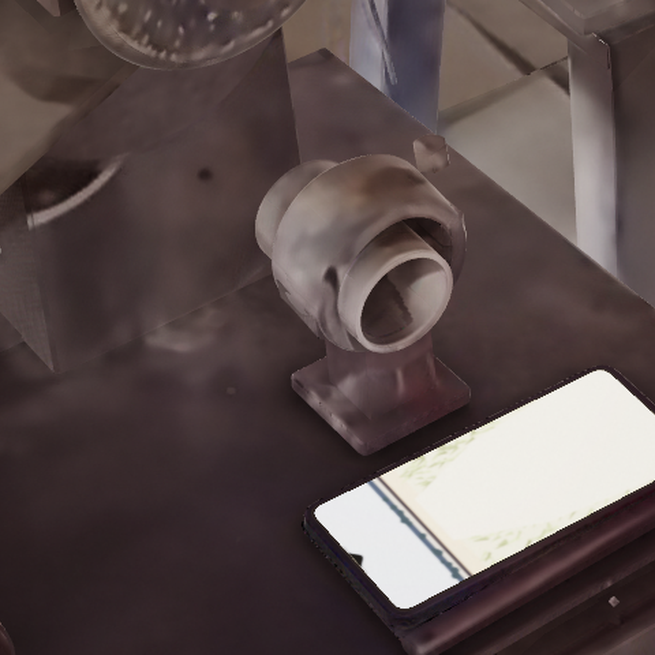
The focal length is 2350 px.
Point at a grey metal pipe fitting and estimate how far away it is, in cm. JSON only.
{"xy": [355, 373], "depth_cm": 101.9}
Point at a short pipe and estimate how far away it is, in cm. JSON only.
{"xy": [377, 306], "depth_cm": 101.0}
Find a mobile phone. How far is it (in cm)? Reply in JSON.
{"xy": [461, 512], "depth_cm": 98.6}
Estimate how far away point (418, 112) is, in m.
1.703
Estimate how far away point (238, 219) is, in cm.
108.0
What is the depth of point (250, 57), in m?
1.030
